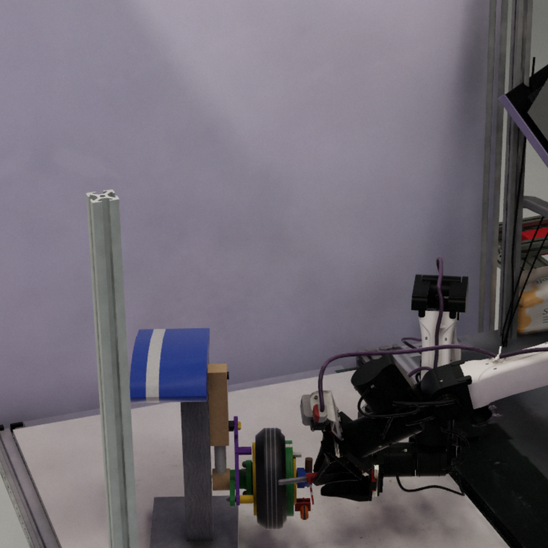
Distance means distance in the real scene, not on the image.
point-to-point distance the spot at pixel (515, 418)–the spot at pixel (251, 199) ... 0.6 m
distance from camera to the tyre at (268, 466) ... 2.8 m
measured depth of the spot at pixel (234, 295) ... 3.5 m
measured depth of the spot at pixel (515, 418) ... 3.4 m
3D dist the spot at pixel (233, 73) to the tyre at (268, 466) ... 0.8 m
